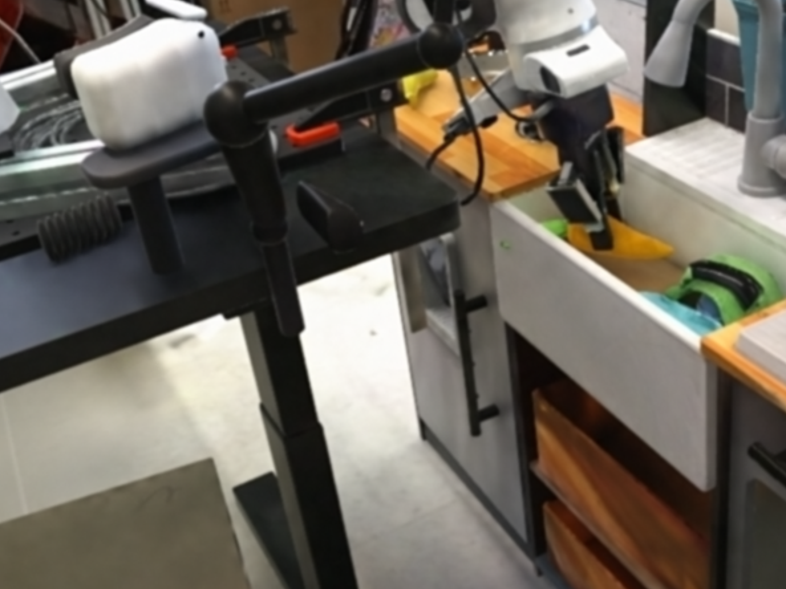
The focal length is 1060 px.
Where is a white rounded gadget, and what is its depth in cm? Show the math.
Position in the image: (132, 78)
Edges: (85, 115), (213, 30)
Span in pixels = √((213 − 85)² + (115 − 30)²) = 154 px
True span ≈ 10.0 cm
Distance = focal length × true span / span in pixels = 1060 × 10.0 / 154 = 68.8 cm
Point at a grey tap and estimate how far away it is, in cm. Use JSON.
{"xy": [675, 41], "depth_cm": 93.6}
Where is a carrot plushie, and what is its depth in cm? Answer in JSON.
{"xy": [644, 247], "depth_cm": 104.6}
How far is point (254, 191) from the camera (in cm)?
67.2
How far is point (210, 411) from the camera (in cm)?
179.2
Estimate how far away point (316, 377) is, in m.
1.84
